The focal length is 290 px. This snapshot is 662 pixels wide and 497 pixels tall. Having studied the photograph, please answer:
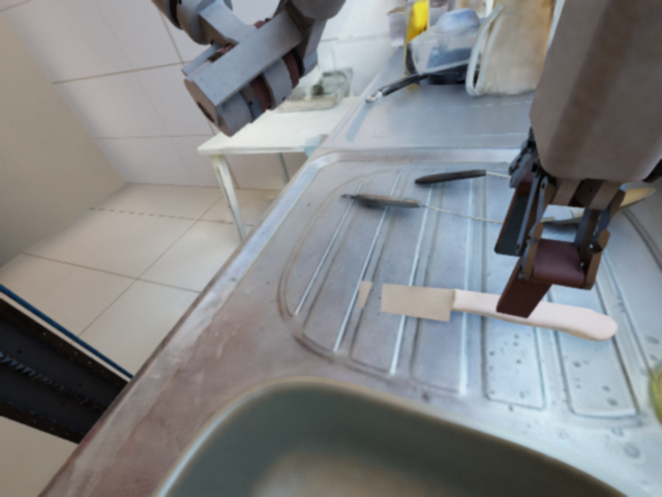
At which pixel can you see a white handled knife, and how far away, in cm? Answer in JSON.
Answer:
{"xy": [581, 323], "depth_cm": 22.8}

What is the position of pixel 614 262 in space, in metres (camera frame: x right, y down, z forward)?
(0.273, 0.013, 0.280)

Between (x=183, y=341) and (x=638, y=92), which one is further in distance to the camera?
(x=183, y=341)

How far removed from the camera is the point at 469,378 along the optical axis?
0.23m

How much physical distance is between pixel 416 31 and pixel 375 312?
3.178ft

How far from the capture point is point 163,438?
0.24m

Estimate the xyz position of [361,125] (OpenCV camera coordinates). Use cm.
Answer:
(6.9, -27.8, 66.0)

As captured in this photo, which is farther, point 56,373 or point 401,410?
point 56,373

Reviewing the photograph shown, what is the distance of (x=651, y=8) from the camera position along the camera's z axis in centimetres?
9.1

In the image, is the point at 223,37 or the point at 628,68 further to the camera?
the point at 223,37

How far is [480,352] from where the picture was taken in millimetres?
242

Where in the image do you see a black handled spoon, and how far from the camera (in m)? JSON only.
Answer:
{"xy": [422, 180], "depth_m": 0.423}

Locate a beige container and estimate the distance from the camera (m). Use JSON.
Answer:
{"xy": [507, 24], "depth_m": 0.576}

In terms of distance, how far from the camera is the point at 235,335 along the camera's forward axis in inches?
11.65

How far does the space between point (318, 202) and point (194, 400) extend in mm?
297

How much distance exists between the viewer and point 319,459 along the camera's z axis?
11.71 inches

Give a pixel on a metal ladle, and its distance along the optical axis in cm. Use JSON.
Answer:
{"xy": [378, 199], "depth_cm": 39.7}

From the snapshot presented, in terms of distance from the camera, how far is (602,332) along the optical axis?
22.1cm

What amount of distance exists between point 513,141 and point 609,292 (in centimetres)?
32.6

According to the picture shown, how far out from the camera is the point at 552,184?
0.14 meters

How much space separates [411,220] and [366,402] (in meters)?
0.23
